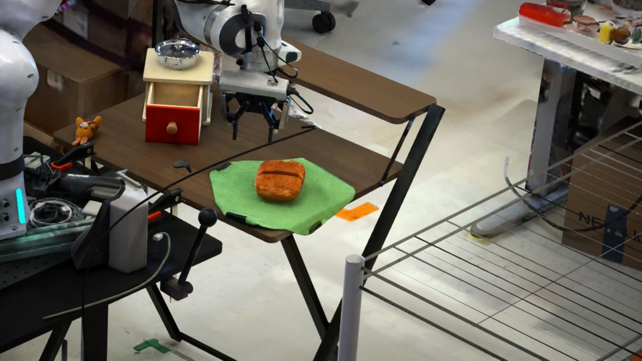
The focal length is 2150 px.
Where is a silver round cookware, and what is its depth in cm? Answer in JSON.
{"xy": [164, 47], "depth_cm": 471.6}
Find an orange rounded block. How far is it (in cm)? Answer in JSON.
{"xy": [271, 186], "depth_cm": 438.5}
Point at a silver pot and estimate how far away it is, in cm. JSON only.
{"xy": [162, 58], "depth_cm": 468.6}
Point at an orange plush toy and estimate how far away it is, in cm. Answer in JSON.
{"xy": [84, 133], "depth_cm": 458.7}
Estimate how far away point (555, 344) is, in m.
5.355
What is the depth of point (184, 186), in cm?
445.5
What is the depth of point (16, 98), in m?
3.868
